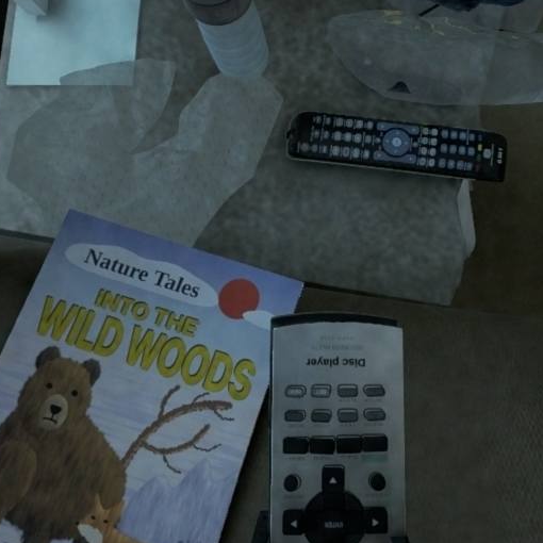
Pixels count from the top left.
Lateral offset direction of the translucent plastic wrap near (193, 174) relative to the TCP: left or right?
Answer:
left
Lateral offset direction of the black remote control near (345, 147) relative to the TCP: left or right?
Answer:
right
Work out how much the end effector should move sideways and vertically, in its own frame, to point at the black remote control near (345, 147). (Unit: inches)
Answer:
0.7 right; 9.0 up
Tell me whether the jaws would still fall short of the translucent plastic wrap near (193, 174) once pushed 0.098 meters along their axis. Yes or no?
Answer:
yes
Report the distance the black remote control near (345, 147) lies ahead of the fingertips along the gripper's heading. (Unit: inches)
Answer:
7.1
